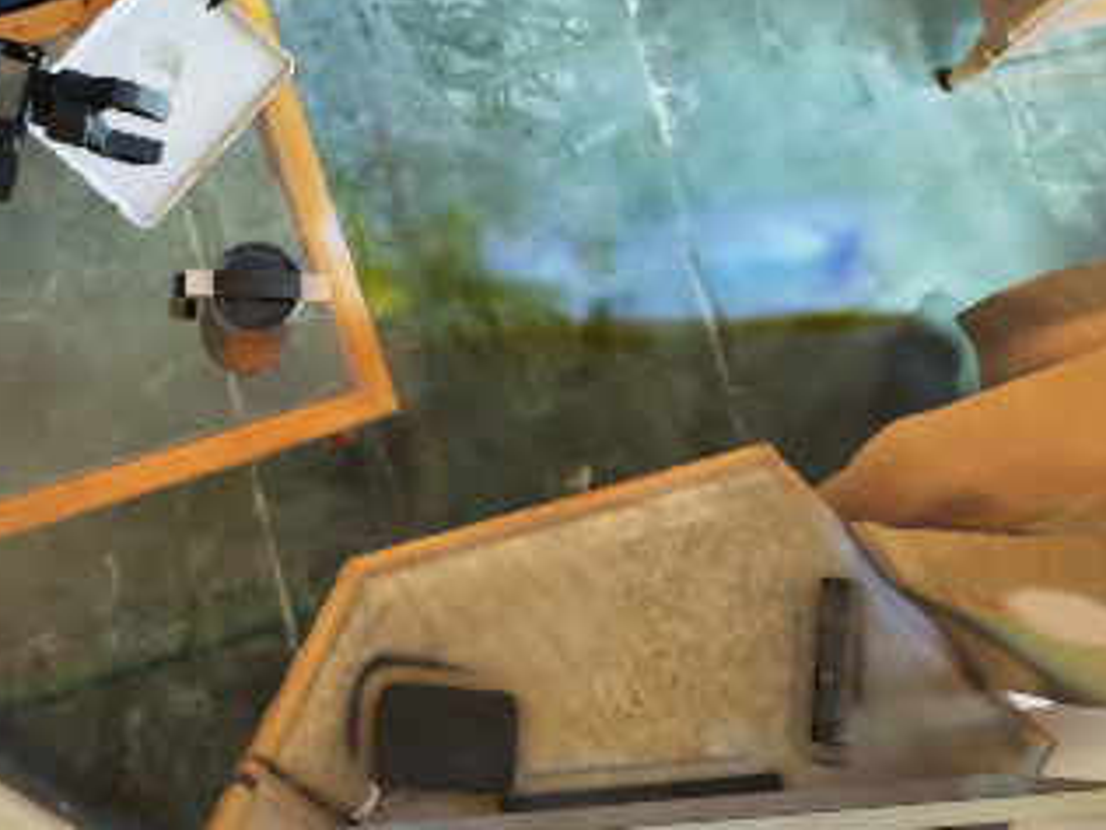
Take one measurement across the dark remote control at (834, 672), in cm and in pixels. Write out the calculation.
True span ≈ 17.4 cm
Edge pixels: (829, 742), (841, 577)
Apparent span = √((841 - 829)² + (742 - 577)²) = 165 px
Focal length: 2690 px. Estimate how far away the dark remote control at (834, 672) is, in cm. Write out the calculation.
Depth = focal length × true span / apparent span = 2690 × 17.4 / 165 = 283.7 cm
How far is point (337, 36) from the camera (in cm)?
367.7
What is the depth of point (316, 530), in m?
3.560
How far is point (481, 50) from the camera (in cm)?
368.1
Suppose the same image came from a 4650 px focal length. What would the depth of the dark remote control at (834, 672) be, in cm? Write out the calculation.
Depth = focal length × true span / apparent span = 4650 × 17.4 / 165 = 490.4 cm
